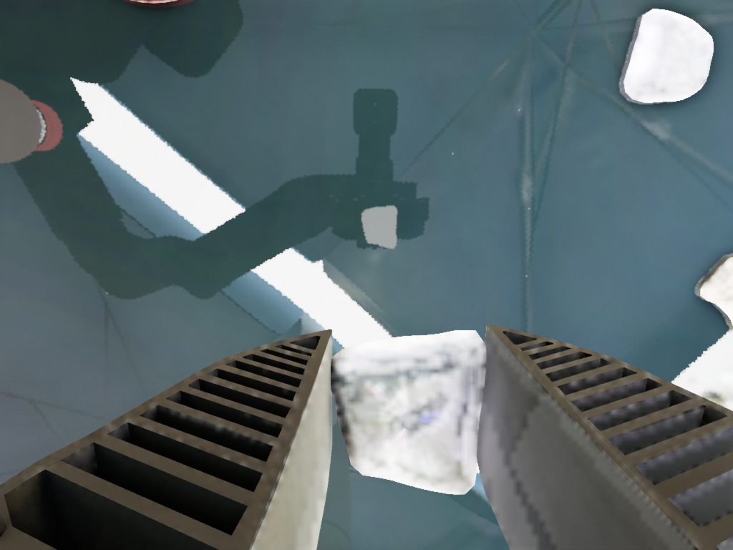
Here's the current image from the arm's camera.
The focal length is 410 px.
does point (416, 43) sit closer to the lens than point (678, 468) does -> Nope
What's the z-distance of point (451, 400) from the camera? (in cm) -> 6.8 centimeters
Estimate the true distance between point (451, 400) and point (416, 160). (in cm) -> 13.0 centimeters
